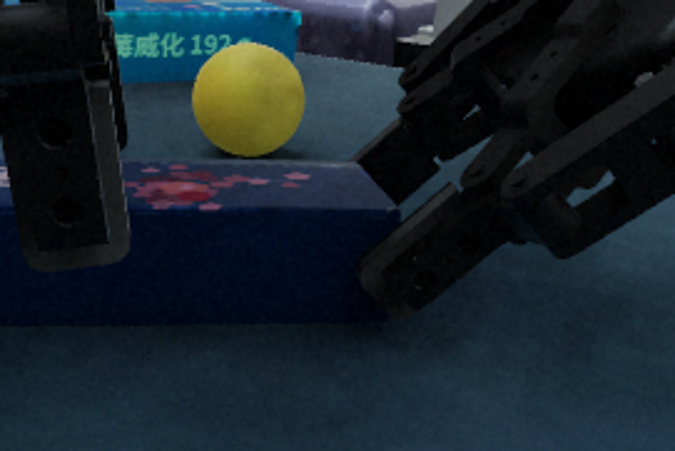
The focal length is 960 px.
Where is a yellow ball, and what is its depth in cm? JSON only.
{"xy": [242, 115], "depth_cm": 41.4}
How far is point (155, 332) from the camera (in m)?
0.267
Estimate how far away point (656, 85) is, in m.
0.230
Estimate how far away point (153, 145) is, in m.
0.451
